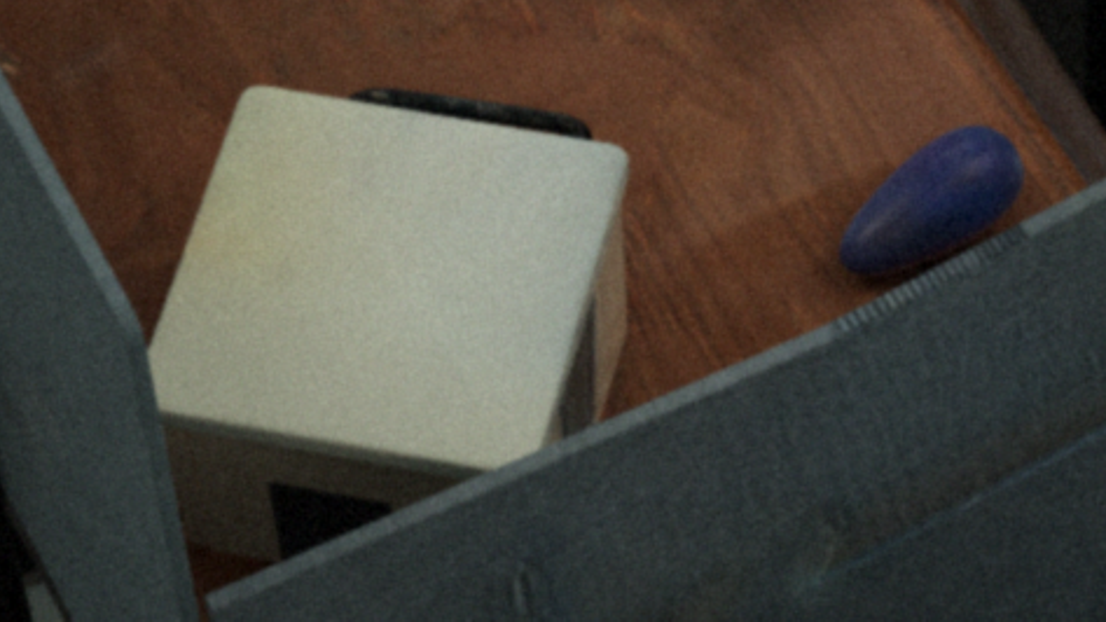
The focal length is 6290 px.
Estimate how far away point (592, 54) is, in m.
2.461
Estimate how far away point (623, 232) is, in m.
2.407
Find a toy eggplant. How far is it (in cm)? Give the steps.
Pixel: (903, 230)
Edges: (841, 263), (1016, 147)
Span in the image = sqrt((1016 - 841)**2 + (263 - 147)**2) = 210 px
True span ~ 8.0 cm
Distance = focal length * true span / span in the image = 6290 * 8.0 / 210 = 239.6 cm
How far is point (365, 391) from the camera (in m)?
2.241
